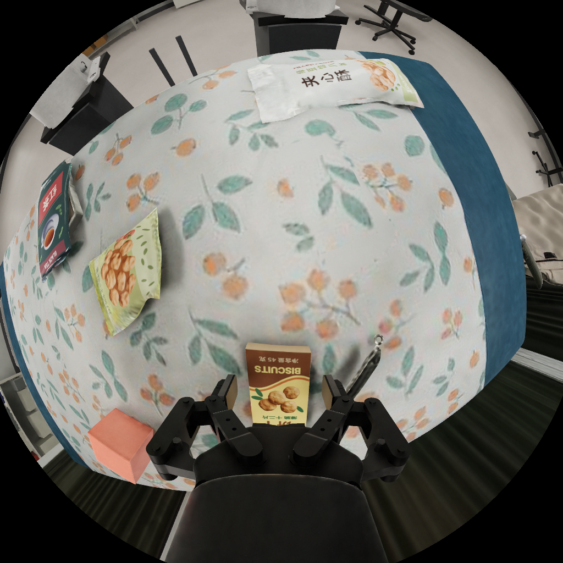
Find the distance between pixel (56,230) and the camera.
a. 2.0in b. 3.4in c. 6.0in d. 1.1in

c.

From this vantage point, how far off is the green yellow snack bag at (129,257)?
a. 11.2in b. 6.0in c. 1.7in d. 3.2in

b.

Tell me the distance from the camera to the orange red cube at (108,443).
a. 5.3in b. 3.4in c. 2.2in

a.

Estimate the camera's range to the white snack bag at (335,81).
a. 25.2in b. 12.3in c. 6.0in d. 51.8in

c.

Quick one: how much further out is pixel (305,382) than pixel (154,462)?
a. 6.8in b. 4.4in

b.

